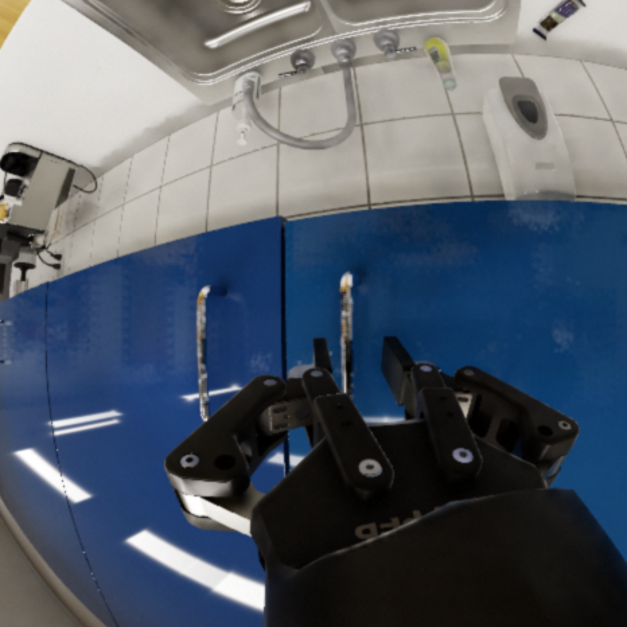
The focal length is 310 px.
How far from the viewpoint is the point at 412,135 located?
557mm

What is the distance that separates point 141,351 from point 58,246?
134.8 centimetres

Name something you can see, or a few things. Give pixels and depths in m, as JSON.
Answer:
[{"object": "cupboard door", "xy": [20, 393], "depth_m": 0.454}, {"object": "dispenser", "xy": [528, 113], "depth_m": 0.374}, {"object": "faucet spout", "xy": [249, 84], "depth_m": 0.452}, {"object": "espresso machine", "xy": [35, 213], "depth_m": 0.723}]

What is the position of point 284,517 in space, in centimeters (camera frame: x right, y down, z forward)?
(-0.6, 4.6, 6.1)

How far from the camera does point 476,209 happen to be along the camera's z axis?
0.178 meters

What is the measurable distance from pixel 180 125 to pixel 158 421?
91.8 centimetres

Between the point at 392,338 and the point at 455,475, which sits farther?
the point at 392,338

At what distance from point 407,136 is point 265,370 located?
57.5 cm

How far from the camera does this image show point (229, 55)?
23.36 inches

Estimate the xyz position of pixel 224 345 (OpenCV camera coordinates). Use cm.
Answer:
(-7.1, 2.5, 24.2)

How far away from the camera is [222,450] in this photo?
0.259 ft

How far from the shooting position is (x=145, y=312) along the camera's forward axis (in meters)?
0.282

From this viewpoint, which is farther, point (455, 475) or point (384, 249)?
point (384, 249)

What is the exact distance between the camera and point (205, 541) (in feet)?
0.802

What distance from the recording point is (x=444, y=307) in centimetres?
18.4

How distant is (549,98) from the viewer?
43.8 cm

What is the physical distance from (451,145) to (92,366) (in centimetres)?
71.3

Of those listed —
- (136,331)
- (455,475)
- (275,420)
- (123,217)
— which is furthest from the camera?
(123,217)
